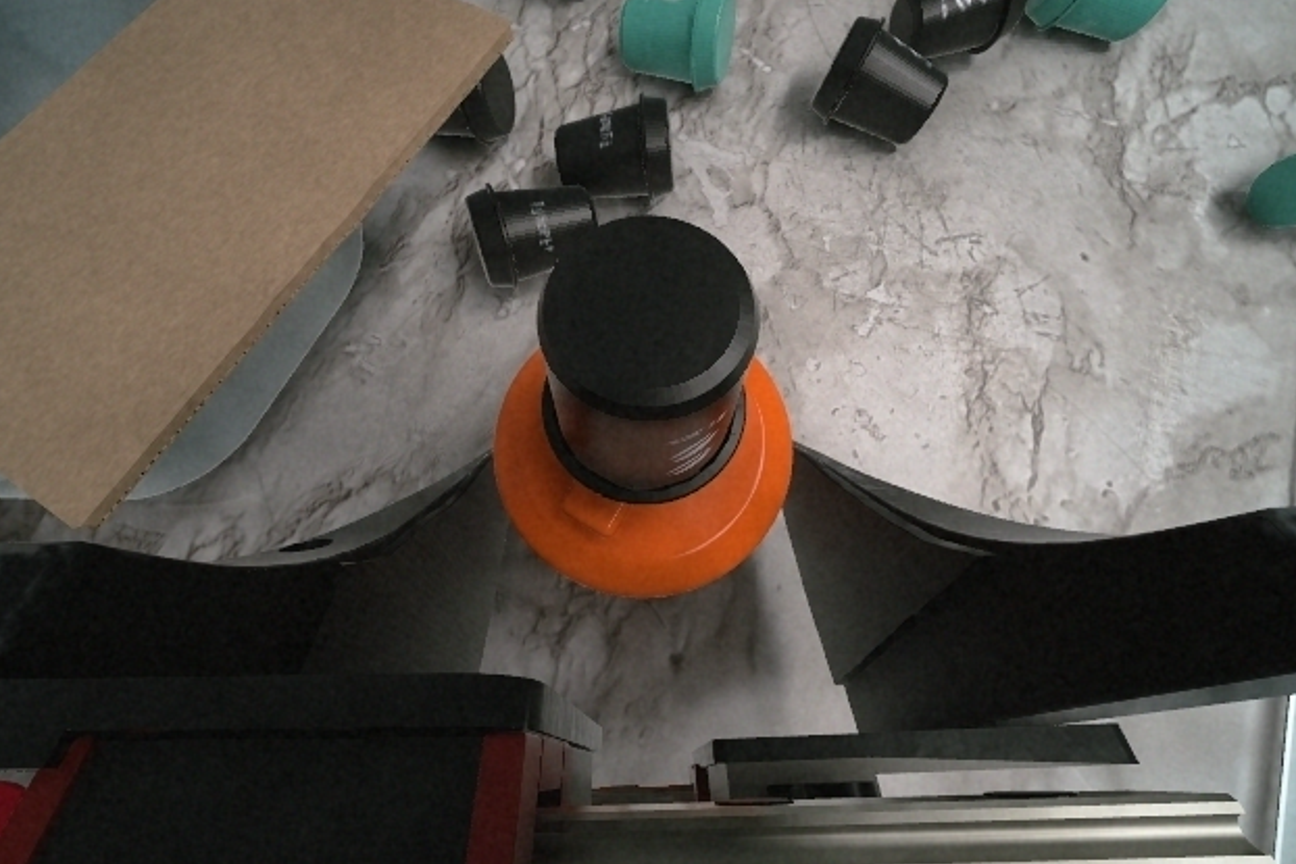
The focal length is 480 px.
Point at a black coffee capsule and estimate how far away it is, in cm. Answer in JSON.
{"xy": [613, 169], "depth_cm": 17.5}
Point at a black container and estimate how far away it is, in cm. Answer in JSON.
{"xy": [665, 352], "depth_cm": 5.1}
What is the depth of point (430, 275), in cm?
19.1
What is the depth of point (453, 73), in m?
0.121
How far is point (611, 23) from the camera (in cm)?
22.4
